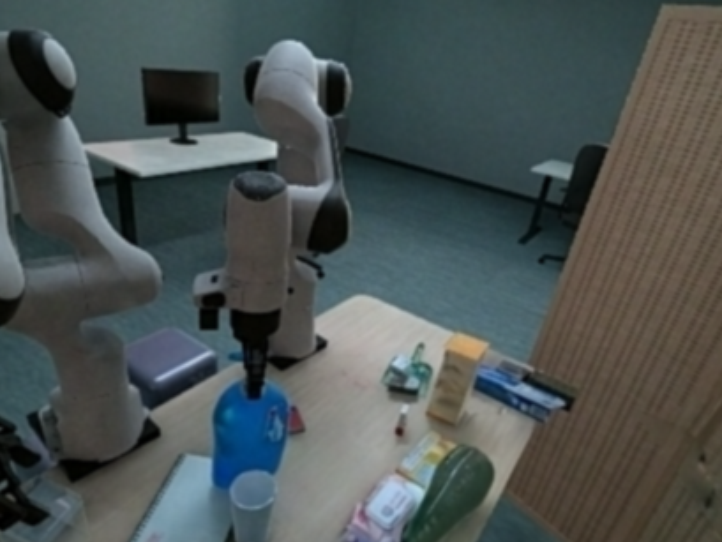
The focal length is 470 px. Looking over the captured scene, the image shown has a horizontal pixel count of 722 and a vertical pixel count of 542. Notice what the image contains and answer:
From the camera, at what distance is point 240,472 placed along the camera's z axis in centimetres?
79.7

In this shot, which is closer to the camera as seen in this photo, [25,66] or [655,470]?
[25,66]

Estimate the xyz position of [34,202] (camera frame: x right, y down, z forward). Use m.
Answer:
(-0.503, -0.103, 0.725)

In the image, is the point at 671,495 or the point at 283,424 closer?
the point at 283,424

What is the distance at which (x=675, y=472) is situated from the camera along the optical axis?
52.85 inches

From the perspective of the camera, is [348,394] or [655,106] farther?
[655,106]

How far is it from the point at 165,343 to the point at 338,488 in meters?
0.633

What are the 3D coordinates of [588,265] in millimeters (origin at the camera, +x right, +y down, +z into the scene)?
(723, -11, 1483)

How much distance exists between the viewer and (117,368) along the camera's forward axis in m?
0.830

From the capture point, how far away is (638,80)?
132.9 cm

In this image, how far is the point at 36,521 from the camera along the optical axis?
0.531 meters

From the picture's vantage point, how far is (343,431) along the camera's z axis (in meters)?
1.035

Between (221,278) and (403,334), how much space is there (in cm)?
86.7

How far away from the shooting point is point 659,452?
1382 millimetres

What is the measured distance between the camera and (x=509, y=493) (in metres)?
1.793

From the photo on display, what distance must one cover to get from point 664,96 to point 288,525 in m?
1.411

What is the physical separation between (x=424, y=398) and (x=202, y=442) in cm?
54.0
